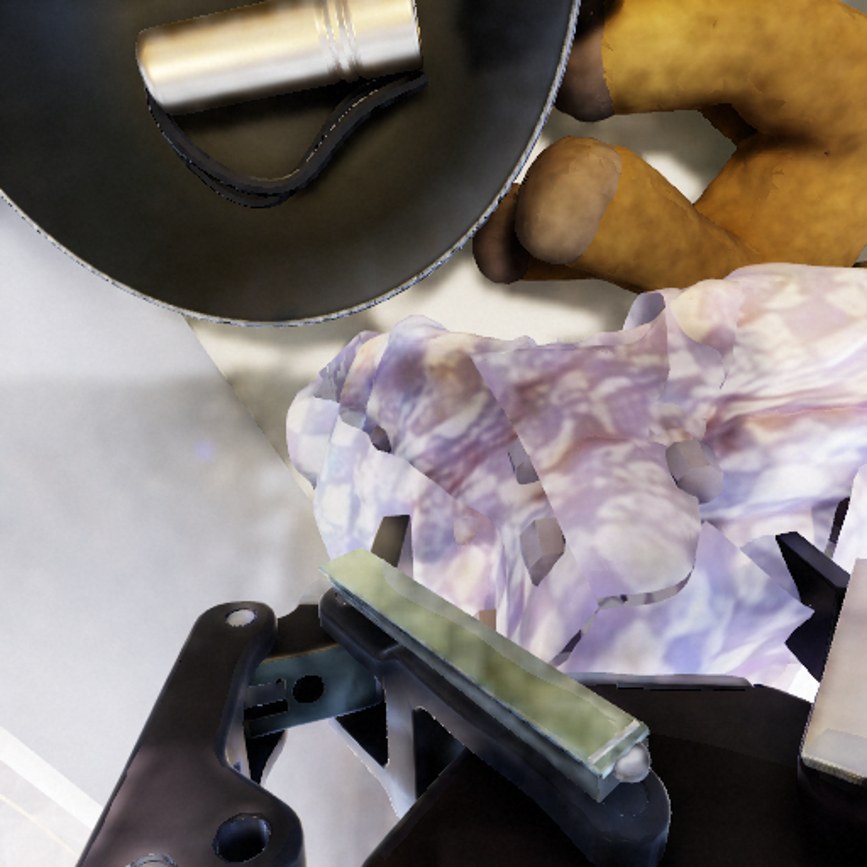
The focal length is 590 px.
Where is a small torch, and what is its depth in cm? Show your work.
Pixel: (217, 68)
Edges: (161, 128), (419, 69)
Apparent span = √((419 - 161)² + (128 - 69)²) = 265 px
True span ≈ 9.0 cm
Depth = focal length · true span / apparent span = 590 · 9.0 / 265 = 20.0 cm
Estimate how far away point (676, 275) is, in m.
0.182
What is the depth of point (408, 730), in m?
0.090
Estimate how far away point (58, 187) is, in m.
0.182
